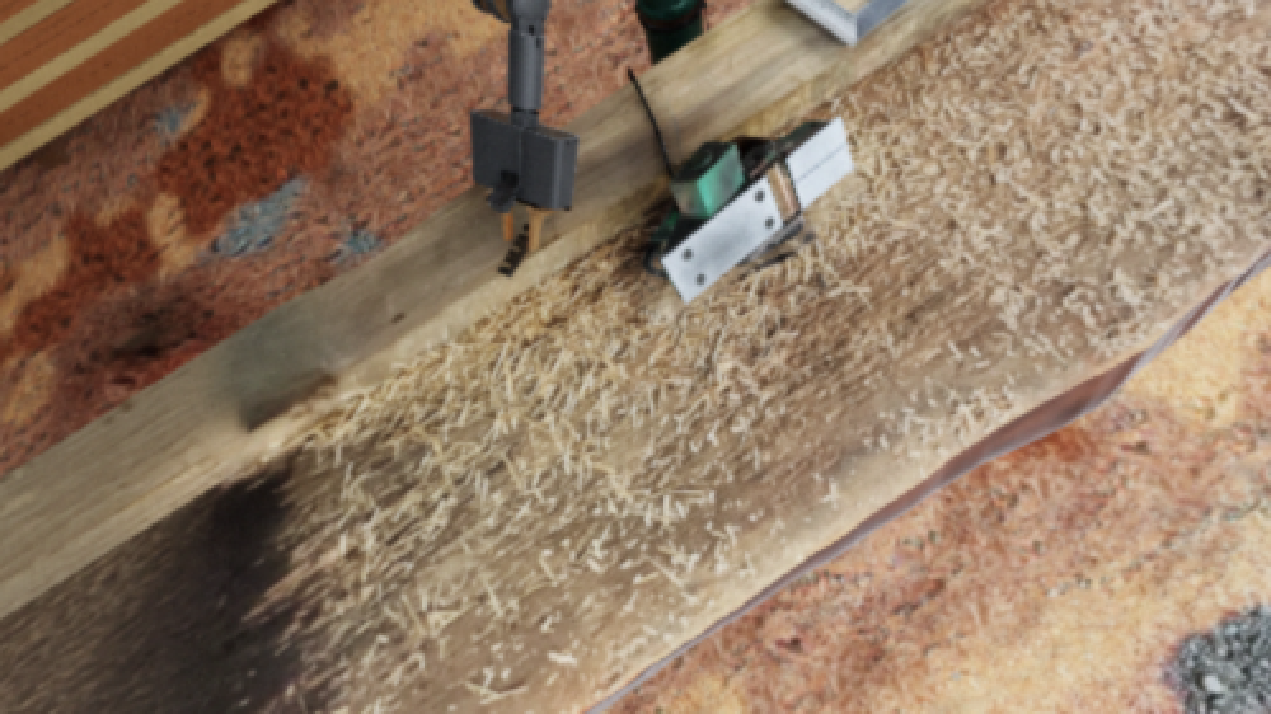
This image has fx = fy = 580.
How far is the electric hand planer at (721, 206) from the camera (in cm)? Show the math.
Physical span ≈ 30.7 cm
Opposite edges: (643, 256), (843, 131)
Span in the image = √((843 − 643)² + (256 − 131)²) = 236 px
Distance from the camera = focal length × physical span ÷ span in the image = 580 × 30.7 ÷ 236 = 75.4 cm
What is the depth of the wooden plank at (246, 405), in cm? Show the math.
Physical span ≈ 18.2 cm
Opposite edges: (211, 348), (274, 449)
Span in the image = √((274 − 211)² + (449 − 348)²) = 119 px
Distance from the camera = focal length × physical span ÷ span in the image = 580 × 18.2 ÷ 119 = 88.7 cm
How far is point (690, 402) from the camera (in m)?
0.789
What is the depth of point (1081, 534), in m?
1.383
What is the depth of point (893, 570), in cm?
143.4
